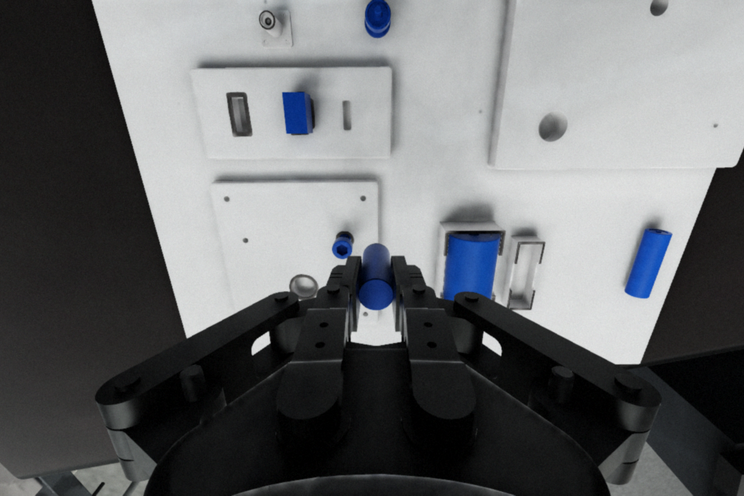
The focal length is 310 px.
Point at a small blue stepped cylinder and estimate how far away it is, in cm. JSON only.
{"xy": [376, 19], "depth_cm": 16.2}
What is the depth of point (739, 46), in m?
0.166
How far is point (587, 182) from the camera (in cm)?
20.7
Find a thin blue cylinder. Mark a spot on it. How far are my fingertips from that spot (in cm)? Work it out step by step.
Where the fingertips would meet: at (376, 279), depth ≈ 15.5 cm
Thin blue cylinder: at (658, 242), depth ≈ 20.7 cm
Ahead = object depth − fingertip depth = 20.7 − 15.5 = 5.2 cm
Right of the fingertips ≈ 19.3 cm
Down from the fingertips ≈ -2.0 cm
Straight-line distance = √(ahead² + right² + down²) = √(5.2² + 19.3² + (-2.0)²) = 20.1 cm
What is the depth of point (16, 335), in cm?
25.9
